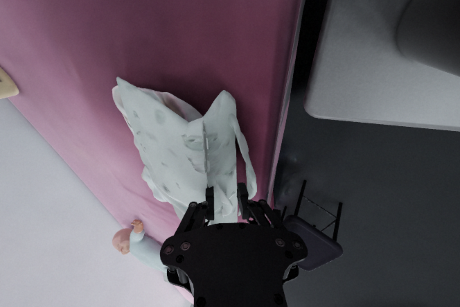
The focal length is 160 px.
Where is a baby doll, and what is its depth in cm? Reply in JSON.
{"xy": [137, 247], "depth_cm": 68.7}
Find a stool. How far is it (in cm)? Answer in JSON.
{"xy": [324, 253], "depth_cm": 78.0}
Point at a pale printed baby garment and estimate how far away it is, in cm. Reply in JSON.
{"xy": [193, 152], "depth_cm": 12.4}
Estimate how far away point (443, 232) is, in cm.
76.3
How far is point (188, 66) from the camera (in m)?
0.144
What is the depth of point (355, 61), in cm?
39.6
